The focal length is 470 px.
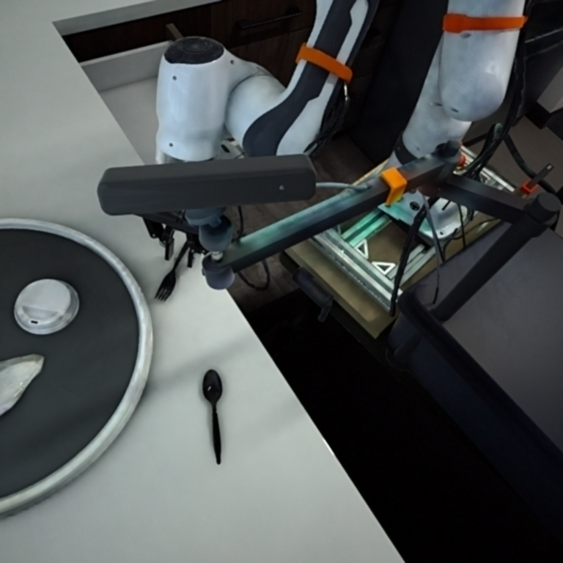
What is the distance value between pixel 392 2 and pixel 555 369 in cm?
146.4

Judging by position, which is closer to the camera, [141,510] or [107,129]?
[141,510]

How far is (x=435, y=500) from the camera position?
151.1cm

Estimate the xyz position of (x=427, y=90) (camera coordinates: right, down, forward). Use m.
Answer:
(0.276, -0.360, 0.884)

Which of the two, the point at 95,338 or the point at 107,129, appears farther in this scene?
the point at 107,129

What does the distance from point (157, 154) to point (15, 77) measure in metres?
0.58

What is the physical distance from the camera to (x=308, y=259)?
1.02m

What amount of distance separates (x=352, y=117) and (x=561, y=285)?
58.83 inches

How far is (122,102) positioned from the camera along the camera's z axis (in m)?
1.19

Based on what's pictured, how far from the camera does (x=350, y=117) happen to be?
212.1 cm

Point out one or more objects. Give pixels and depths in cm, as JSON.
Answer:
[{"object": "white cup lid", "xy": [31, 308], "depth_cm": 70.2}, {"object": "black spoon", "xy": [212, 387], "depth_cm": 72.0}, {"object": "black plastic fork", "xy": [170, 280], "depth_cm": 79.4}]

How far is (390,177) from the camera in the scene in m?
0.51

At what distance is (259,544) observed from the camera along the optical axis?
2.056 feet

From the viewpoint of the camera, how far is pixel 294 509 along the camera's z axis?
2.143 feet

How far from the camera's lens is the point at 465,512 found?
1.51 metres

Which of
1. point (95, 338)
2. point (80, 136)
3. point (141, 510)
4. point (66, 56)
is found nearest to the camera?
point (141, 510)

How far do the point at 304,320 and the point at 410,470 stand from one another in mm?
603

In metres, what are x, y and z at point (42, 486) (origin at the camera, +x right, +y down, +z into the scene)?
(-0.302, 0.259, 0.592)
